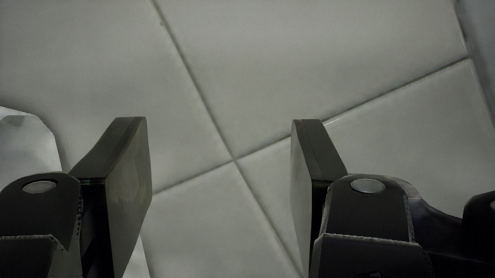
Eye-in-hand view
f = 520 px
How far does the arm still need to advance before the fingertips are even with pixel 335,144?
1: 0.071 metres 2: 0.148 metres 3: 0.102 metres

3

What do the fingertips have to move, sideways, up/down and forward/back, to reach pixel 347,68?
1: 0.049 metres to the left; 0.000 metres up; 0.102 metres forward 2: 0.049 metres to the right; 0.000 metres up; 0.102 metres forward

2

How far would my fingertips travel in a straight line to get to pixel 486,151?
1: 0.047 metres 2: 0.086 metres 3: 0.158 metres 4: 0.026 metres

3

So is pixel 335,144 left of the fingers, or right of them?
1: right 2: left

1

